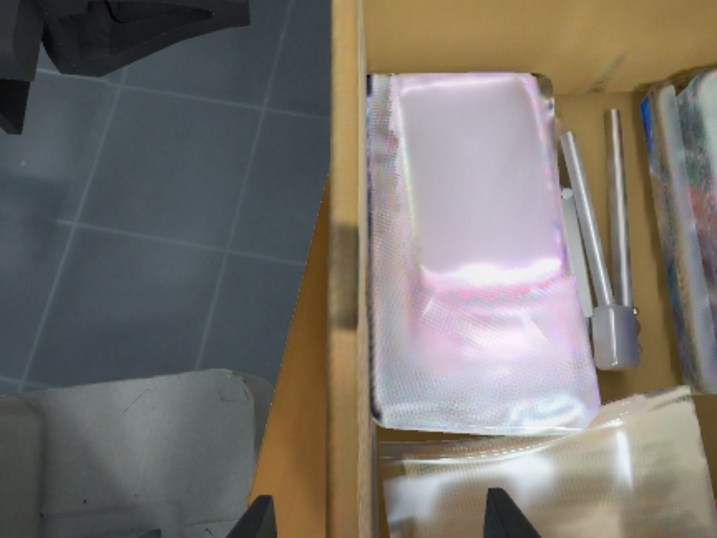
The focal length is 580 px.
Q: How big is the depth gap between the point at (x=661, y=120) and the point at (x=490, y=474)? Roughly is fine.
A: ~5 centimeters
Q: Which is nearer to the camera, would you say: the point at (x=339, y=210) or the point at (x=478, y=52)?
A: the point at (x=339, y=210)
Q: Which one is more distant from the lens: the point at (x=568, y=462) or the point at (x=115, y=384)?
A: the point at (x=115, y=384)
Q: I need to know if the point at (x=356, y=90) is closer than 22 centimeters to the camera. (yes/no)
A: yes
